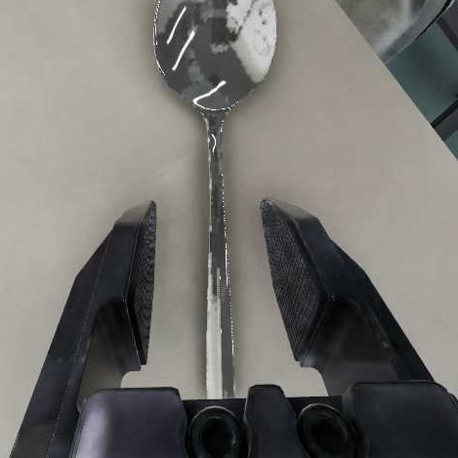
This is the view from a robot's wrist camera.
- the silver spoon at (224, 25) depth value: 10.7 centimetres.
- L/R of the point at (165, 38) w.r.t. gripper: Left.
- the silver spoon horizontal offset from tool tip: Right by 0.4 centimetres.
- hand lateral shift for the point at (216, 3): Right by 0.1 centimetres.
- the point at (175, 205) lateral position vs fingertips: Left by 1.5 centimetres.
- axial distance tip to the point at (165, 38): 3.6 centimetres.
